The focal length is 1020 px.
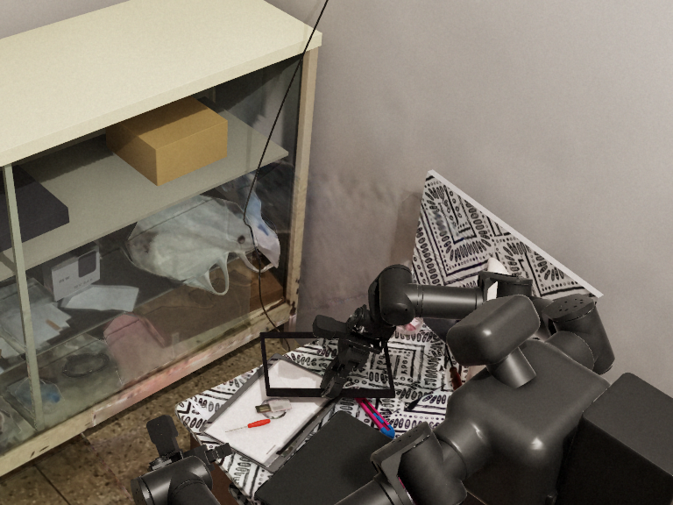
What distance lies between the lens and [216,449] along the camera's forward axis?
2081 mm

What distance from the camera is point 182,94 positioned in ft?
8.623

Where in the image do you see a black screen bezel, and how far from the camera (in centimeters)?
(279, 390), 247.5 centimeters

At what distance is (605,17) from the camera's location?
207.1 cm

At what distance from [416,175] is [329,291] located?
731 mm

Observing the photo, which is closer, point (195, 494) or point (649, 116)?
point (195, 494)

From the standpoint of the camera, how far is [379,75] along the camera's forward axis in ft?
9.033

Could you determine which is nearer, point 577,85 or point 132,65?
point 577,85

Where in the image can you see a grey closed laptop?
[308,430]

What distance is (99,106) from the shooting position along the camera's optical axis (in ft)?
8.200

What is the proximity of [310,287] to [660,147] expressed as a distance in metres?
1.613

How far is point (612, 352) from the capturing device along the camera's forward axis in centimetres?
194.9

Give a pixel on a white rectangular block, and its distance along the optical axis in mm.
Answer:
(266, 408), 2467 mm

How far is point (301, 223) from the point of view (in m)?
3.295

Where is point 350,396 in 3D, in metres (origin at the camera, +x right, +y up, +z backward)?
(0.033, -0.351, -2.480)

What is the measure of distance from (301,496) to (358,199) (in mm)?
1049

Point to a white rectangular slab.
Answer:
(242, 440)

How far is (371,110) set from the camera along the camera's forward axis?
2.835 metres

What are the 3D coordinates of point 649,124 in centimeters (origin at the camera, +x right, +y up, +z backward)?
(63.7, 25.9, -207.0)

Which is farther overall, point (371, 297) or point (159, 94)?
point (159, 94)

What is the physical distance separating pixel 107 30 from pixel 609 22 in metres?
1.406
